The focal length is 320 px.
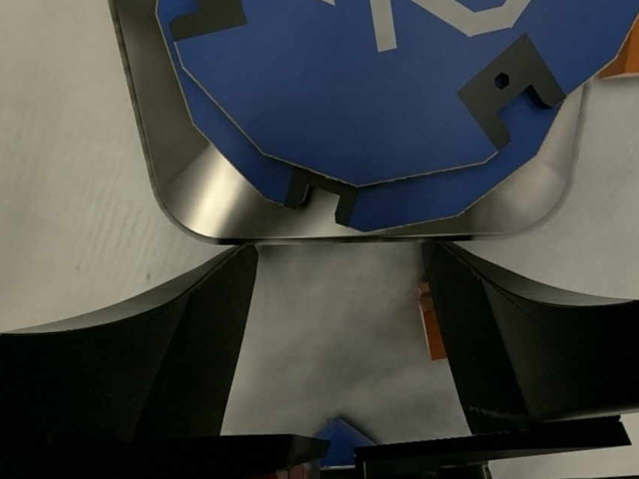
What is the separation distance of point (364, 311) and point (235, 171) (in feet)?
0.325

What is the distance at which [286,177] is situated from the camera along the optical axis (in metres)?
0.098

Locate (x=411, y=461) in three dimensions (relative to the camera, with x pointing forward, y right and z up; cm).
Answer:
(6.6, 2.0, -4.7)

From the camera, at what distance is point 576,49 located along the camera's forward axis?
7.0cm

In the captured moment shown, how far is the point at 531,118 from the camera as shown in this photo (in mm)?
81

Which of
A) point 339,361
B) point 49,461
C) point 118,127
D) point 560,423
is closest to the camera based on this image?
point 49,461

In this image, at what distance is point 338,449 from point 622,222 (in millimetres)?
190

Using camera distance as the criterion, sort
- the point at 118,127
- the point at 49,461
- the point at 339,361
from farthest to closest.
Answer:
the point at 339,361 → the point at 118,127 → the point at 49,461

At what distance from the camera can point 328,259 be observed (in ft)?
0.525

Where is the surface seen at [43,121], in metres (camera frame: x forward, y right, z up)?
(0.160, -0.120, 0.053)

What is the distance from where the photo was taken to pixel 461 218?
99 mm

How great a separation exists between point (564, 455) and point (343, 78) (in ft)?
0.809

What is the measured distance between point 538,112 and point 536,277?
97 mm

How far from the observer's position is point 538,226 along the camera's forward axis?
96 mm

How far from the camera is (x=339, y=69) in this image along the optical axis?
0.268 ft

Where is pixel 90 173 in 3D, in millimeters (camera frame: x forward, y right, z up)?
(165, -104, 31)

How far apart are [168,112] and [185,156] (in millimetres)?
14

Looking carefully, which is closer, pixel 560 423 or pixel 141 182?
pixel 560 423

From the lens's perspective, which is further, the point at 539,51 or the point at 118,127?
the point at 118,127

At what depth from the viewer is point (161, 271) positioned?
6.97 inches

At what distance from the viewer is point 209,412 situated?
0.111 meters

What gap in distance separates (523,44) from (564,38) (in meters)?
0.010
